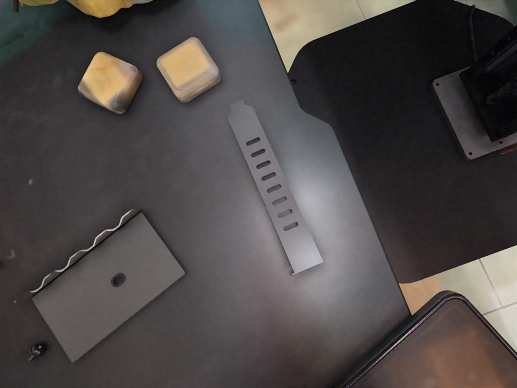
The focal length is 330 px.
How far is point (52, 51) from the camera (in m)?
0.24
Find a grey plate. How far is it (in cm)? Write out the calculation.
Position in the image: (86, 317)
Edges: (51, 331), (164, 242)
Apparent size = sqrt((164 - 51)**2 + (331 - 242)**2) = 144 px
True size ~ 9.3 cm
Depth = focal length * true size / apparent size = 330 * 9.3 / 144 = 21.3 cm
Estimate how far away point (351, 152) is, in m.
0.66
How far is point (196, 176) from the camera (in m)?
0.22
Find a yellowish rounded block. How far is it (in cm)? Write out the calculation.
Position in the image: (107, 75)
Edges: (99, 105), (121, 60)
Apparent size = sqrt((121 - 99)**2 + (105 - 60)**2) = 50 px
True size ~ 3.3 cm
Depth = focal length * true size / apparent size = 330 * 3.3 / 50 = 21.8 cm
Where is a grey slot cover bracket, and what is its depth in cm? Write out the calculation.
Position in the image: (305, 249)
Edges: (235, 102), (306, 268)
Apparent size = sqrt((306 - 235)**2 + (268 - 102)**2) = 181 px
True size ~ 11.8 cm
Depth = focal length * true size / apparent size = 330 * 11.8 / 181 = 21.5 cm
